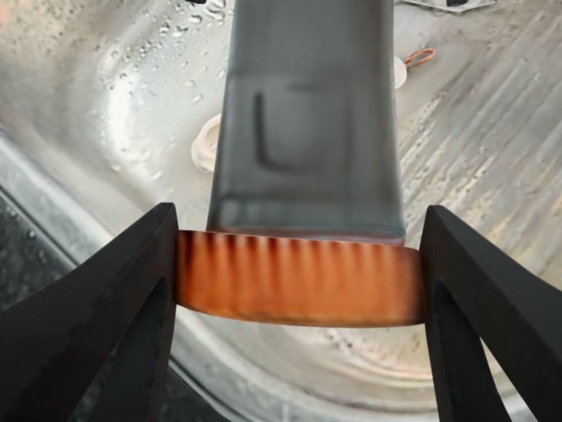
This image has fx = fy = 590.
In camera coordinates, the grey utensil at (x=342, y=211) has a depth of 12 cm.
From the viewpoint of this photo, the point at (x=415, y=31) is 48 cm away.
In this image, the depth of the point at (x=356, y=57) is roughly 13 cm.
From the lens, the point at (x=31, y=17) is about 43 cm away.
In terms of distance to the camera, between the point at (x=344, y=140) and the point at (x=36, y=306) the larger belongs to the point at (x=344, y=140).
In camera coordinates, the point at (x=49, y=116) has a depth of 43 cm.
The vector from the point at (x=356, y=57) to the grey utensil at (x=342, y=211) has a length of 4 cm.
From where the picture was taken, the point at (x=68, y=215) is about 25 cm away.
